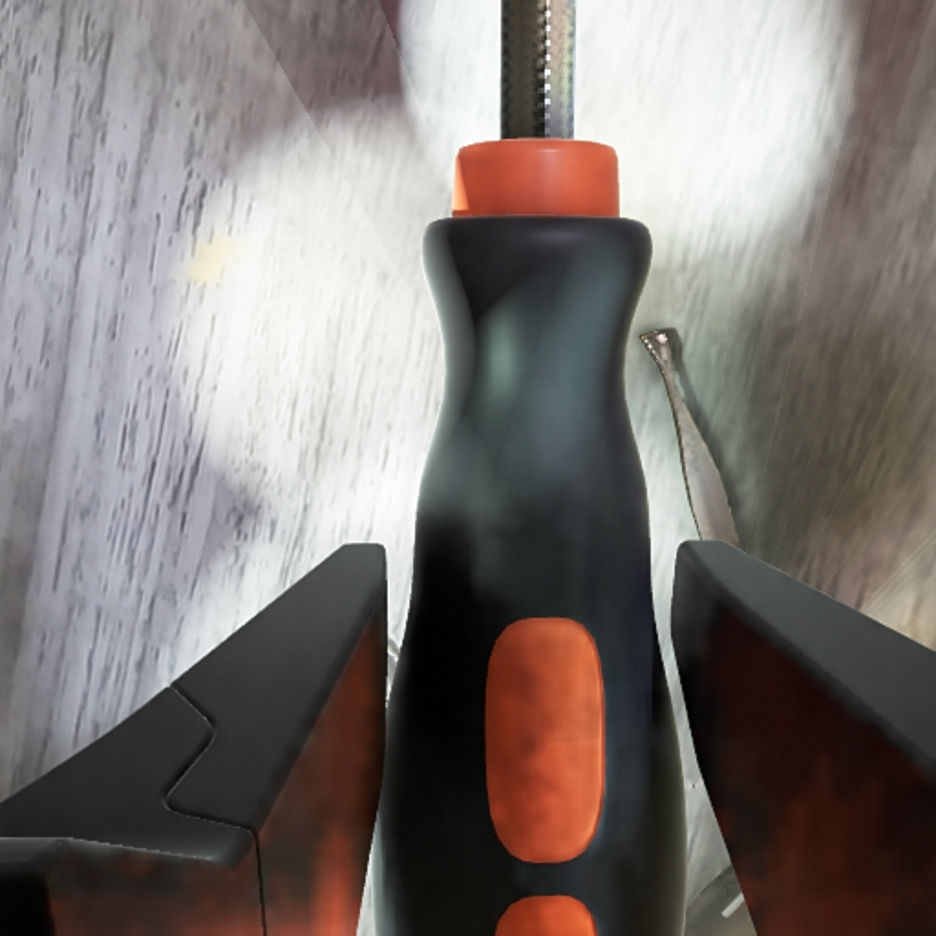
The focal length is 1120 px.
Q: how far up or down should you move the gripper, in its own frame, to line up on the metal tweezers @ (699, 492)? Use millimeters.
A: down: 36
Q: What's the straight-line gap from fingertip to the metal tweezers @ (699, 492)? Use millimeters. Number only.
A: 115
